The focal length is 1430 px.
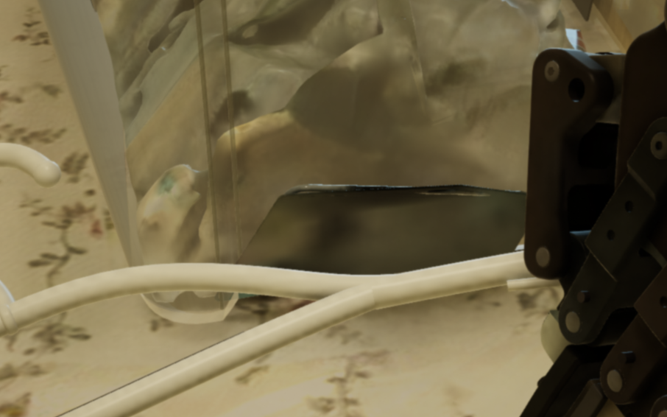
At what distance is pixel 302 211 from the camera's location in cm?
65.7

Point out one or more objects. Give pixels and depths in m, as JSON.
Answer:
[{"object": "white hanger", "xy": [350, 298], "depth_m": 0.425}]

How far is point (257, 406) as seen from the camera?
2.183ft

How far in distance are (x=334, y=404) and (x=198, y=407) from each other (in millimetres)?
64

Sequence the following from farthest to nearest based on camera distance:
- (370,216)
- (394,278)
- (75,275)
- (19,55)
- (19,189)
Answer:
1. (19,55)
2. (19,189)
3. (75,275)
4. (370,216)
5. (394,278)

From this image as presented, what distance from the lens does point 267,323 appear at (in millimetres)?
423

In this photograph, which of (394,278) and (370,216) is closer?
(394,278)

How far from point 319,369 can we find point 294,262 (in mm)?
53

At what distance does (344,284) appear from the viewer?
0.429 m

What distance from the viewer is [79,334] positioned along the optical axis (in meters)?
0.708

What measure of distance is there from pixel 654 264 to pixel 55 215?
1.610 feet

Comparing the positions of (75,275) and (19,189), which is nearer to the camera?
(75,275)

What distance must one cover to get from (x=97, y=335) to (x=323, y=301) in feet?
1.003

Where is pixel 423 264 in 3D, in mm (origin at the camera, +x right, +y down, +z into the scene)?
(45, 28, 715)

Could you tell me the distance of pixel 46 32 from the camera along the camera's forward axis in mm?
951

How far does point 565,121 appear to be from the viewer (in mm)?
363

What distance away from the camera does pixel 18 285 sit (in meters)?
0.740

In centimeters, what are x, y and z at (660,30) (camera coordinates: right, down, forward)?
(7.8, -4.2, 34.0)
